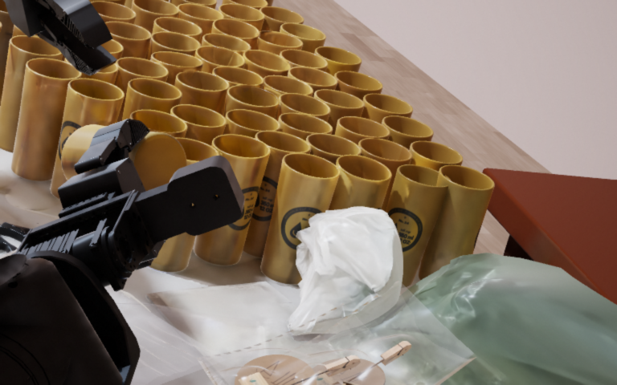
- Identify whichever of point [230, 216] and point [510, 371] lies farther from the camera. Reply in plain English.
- I'd go with point [510, 371].
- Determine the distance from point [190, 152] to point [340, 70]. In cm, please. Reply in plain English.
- They're about 44cm apart.
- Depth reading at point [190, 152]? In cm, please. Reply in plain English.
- Somewhere near 177cm.
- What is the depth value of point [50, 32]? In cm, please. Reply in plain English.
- I'd estimate 163cm.
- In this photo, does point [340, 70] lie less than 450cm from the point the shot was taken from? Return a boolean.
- true
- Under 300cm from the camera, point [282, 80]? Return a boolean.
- true
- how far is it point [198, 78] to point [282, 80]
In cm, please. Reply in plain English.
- It's about 12cm.
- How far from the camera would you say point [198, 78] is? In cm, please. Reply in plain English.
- It's roughly 199cm from the lens.
